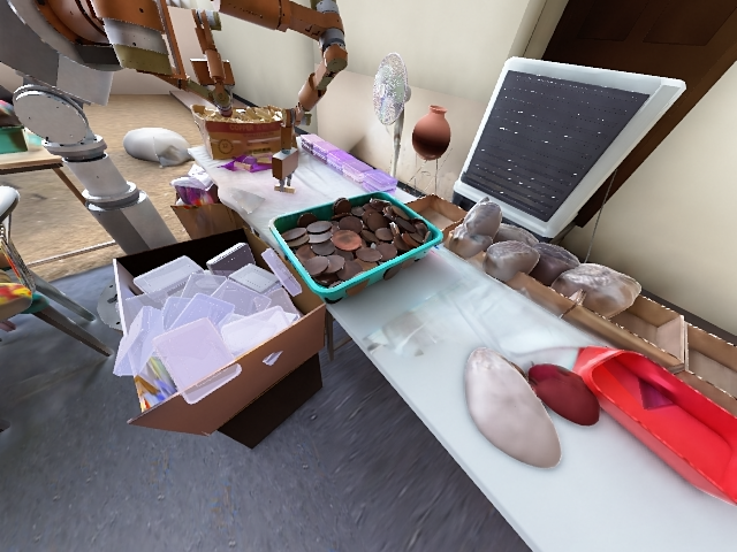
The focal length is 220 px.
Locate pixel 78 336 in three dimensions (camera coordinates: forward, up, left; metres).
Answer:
(1.006, -0.272, 1.302)

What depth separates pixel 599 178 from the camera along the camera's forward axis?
1142 millimetres

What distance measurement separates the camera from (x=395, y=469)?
93.9 cm

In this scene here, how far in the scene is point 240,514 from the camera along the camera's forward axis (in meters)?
0.809

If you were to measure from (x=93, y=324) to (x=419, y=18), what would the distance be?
10.133 feet

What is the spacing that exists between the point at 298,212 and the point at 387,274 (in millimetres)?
361

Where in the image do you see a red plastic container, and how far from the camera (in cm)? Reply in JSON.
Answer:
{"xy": [616, 376], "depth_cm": 55.9}

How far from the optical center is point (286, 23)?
0.494 metres

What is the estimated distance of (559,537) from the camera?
357mm

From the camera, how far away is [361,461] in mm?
946

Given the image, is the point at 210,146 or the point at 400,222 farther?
the point at 210,146

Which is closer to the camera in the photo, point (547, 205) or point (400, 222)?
point (400, 222)

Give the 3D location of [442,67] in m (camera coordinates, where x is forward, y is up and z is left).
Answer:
(1.819, 1.698, -0.603)

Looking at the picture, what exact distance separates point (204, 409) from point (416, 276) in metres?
0.671

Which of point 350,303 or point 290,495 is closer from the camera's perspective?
point 350,303

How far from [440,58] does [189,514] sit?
3.051 m

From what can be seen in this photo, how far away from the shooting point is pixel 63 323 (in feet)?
3.113

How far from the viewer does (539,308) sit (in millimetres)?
700

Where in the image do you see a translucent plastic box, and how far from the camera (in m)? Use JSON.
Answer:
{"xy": [192, 370], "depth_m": 0.444}
